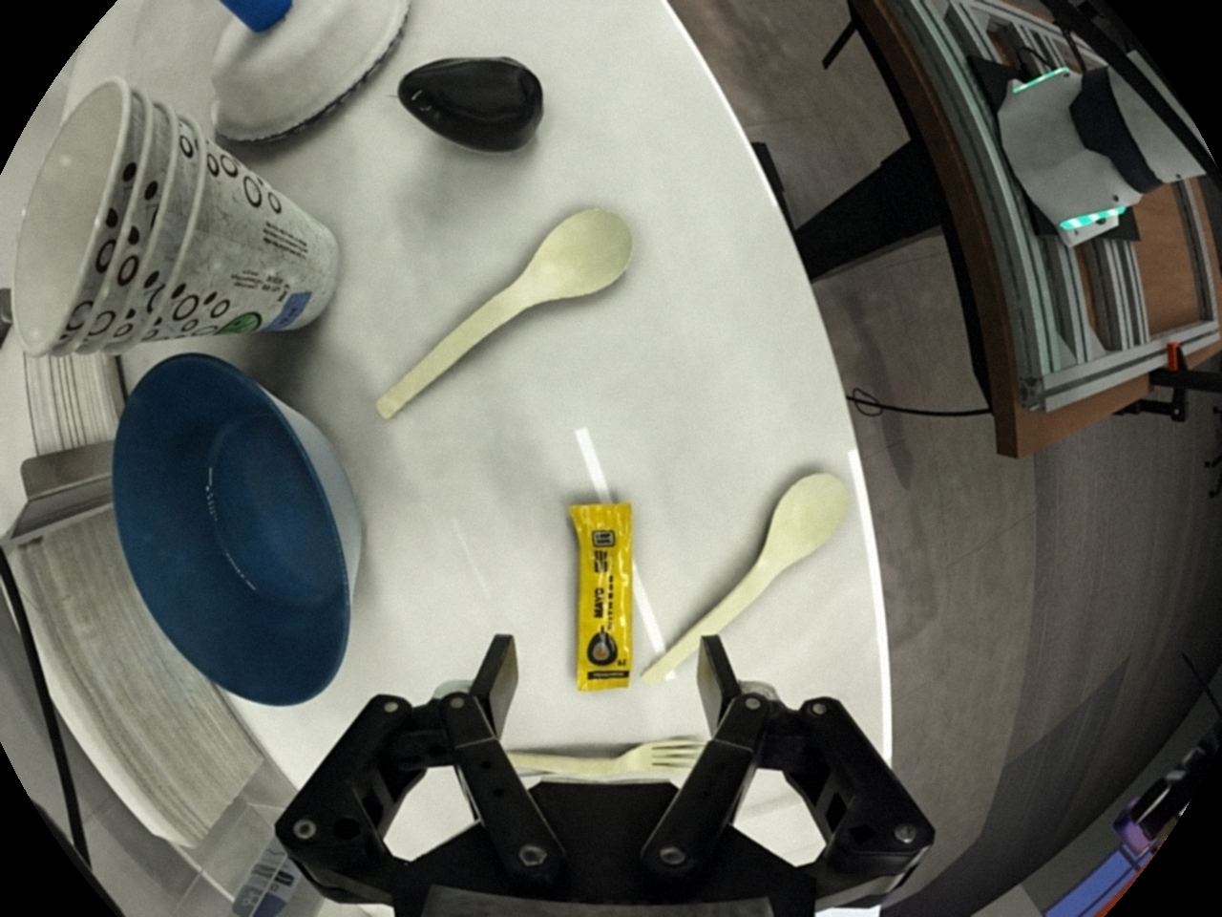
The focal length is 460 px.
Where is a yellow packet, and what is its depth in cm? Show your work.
Pixel: (597, 596)
Endpoints: (578, 598), (631, 596)
Apparent size = sqrt((631 - 578)**2 + (598 - 596)**2) = 53 px
True size ~ 2.6 cm
Distance = focal length * true size / apparent size = 460 * 2.6 / 53 = 22.6 cm
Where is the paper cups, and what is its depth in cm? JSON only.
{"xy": [253, 241], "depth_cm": 12.1}
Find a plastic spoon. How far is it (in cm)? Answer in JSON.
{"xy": [591, 235], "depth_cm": 19.4}
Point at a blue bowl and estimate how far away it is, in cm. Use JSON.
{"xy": [270, 629], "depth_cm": 20.5}
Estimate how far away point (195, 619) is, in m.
0.18
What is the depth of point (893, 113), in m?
0.92
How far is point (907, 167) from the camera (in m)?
0.39
